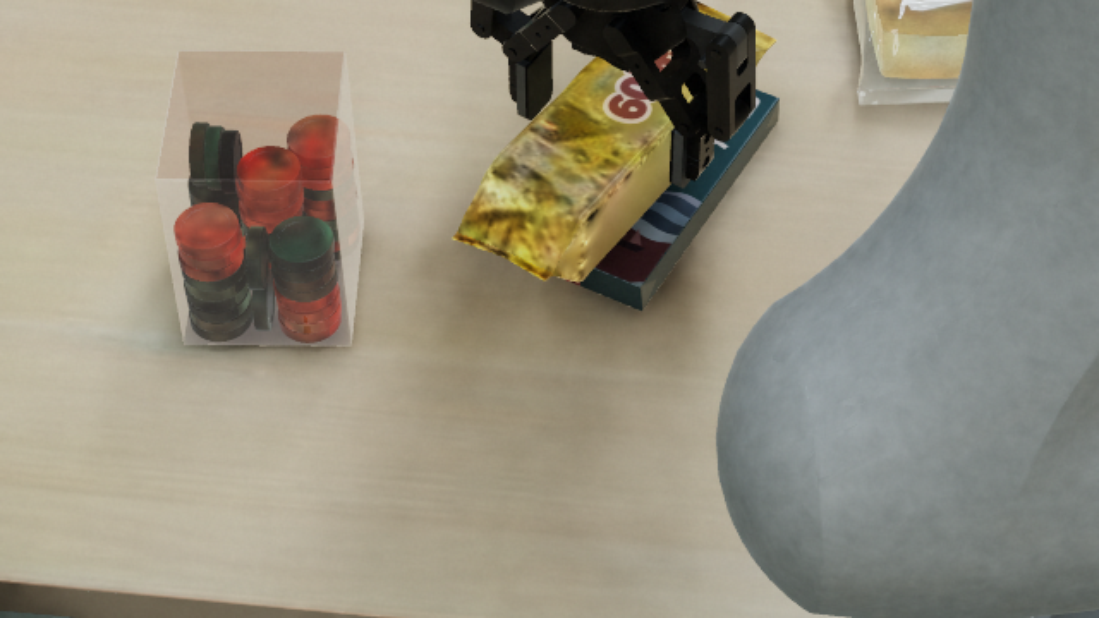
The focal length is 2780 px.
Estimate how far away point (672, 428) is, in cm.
128.0
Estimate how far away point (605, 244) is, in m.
1.318
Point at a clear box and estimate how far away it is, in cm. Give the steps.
Position in the image: (279, 187)
Opposite edges: (257, 345), (260, 51)
Apparent size = sqrt((260 - 257)**2 + (345 - 51)**2) = 294 px
True size ~ 13.9 cm
Distance = focal length * true size / apparent size = 2780 * 13.9 / 294 = 131.4 cm
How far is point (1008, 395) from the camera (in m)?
0.757
